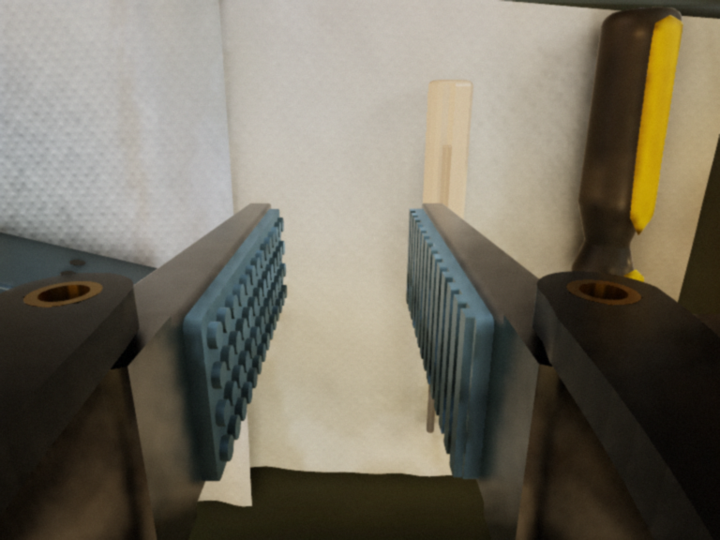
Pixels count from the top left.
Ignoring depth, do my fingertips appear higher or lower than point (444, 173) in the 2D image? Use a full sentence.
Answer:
The fingertips are lower in the 2D image.
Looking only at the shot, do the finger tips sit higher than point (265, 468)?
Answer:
Yes.
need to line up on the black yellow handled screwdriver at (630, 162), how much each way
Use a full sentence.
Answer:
You point straight at the black yellow handled screwdriver at (630, 162) after moving 0.096 metres to the right and 0.014 metres up.
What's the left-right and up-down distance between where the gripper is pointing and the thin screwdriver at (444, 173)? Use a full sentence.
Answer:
In the wrist camera view, aligning the jaws with the thin screwdriver at (444, 173) takes a move of 0.034 metres to the right and 0.009 metres up.
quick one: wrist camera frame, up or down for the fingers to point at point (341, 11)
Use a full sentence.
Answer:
In the wrist camera frame, the gripper points at point (341, 11) by going up.
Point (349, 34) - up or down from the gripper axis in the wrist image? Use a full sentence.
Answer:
To face point (349, 34) head-on, the arm should shift in its camera frame up.
